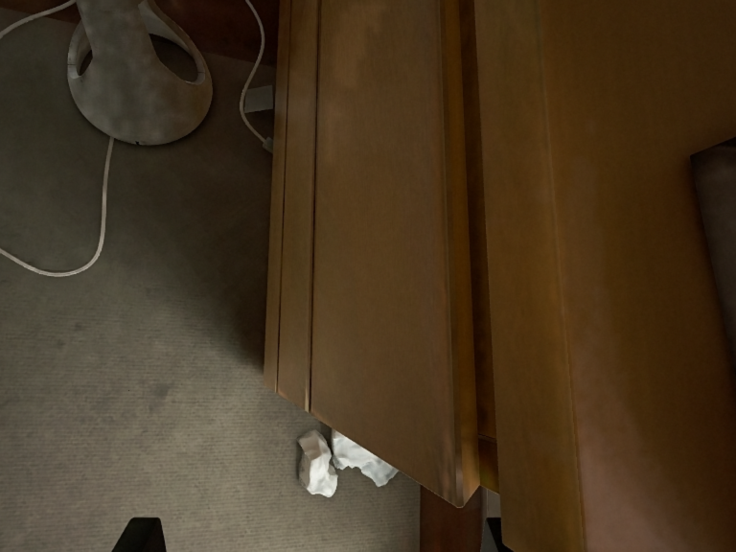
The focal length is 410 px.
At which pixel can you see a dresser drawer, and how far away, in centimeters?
[397,100], 17.4 centimeters

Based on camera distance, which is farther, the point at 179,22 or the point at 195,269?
the point at 179,22

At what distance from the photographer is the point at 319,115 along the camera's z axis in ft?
1.12

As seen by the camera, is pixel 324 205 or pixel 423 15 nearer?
pixel 423 15

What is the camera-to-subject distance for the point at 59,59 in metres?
0.75

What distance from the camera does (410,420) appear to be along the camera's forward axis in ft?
0.47

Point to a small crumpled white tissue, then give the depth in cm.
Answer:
(313, 456), 75.1 cm

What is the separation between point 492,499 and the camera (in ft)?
2.88

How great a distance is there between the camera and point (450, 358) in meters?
0.12

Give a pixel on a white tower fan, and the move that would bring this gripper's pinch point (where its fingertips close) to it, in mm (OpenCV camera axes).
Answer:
(149, 109), offset (-374, -362, 587)

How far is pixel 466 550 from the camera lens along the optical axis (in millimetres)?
884

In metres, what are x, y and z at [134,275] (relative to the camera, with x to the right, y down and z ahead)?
(-0.433, -0.001, 0.739)

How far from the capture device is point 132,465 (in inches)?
27.31

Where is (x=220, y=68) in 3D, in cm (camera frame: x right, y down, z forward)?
(-31.2, -43.8, 85.4)

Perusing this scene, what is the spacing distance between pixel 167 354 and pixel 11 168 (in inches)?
16.83

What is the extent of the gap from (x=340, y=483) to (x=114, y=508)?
0.40 meters

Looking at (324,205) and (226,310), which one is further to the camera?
(226,310)

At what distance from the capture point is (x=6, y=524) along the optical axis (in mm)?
623

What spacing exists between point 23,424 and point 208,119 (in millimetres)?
641

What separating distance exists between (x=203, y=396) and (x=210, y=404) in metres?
0.02
